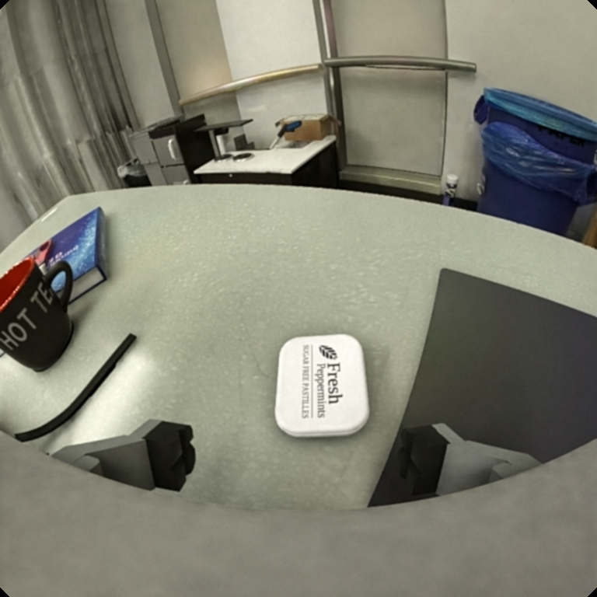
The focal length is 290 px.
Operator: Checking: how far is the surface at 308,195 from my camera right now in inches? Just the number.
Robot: 13.2
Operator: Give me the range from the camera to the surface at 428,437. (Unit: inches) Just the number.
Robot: 2.8
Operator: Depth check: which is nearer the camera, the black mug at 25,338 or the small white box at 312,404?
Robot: small white box
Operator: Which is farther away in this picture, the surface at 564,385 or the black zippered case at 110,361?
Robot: black zippered case at 110,361
